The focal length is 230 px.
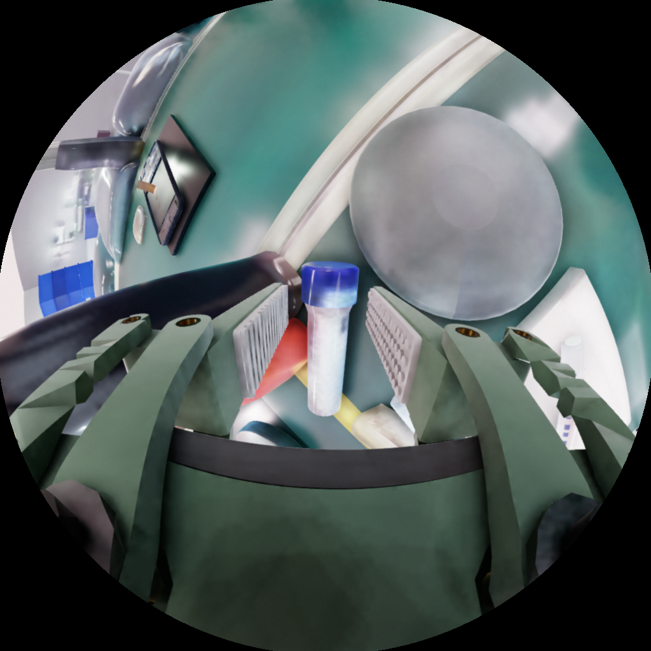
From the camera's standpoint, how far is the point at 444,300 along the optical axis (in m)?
0.106

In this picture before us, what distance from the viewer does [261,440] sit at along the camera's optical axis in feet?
0.745

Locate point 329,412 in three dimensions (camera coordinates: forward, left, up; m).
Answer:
(0.162, -0.003, -0.065)

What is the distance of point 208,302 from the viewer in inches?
4.57

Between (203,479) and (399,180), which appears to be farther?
(399,180)

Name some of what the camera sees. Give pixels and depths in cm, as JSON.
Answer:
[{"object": "round gray disc", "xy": [475, 250], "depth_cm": 8.6}, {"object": "big bag", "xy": [115, 184], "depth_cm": 22.9}, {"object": "small bottle", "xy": [328, 339], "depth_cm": 13.7}, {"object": "dark rectangular electronics", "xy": [167, 212], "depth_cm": 20.3}]

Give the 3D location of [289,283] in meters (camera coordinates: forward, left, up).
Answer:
(0.162, 0.026, 0.030)

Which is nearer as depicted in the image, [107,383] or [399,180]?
[107,383]

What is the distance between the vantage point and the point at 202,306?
0.112m

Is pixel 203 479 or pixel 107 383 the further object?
pixel 107 383

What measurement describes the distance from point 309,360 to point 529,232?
0.493ft

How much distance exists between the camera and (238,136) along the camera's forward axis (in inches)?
5.81

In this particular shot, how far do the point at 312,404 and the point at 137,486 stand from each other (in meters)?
0.160

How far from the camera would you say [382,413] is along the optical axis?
161mm

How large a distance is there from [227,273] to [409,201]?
0.118m

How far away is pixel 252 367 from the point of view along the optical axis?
64 mm

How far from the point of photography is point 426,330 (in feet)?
0.185

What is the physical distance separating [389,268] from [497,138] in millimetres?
96
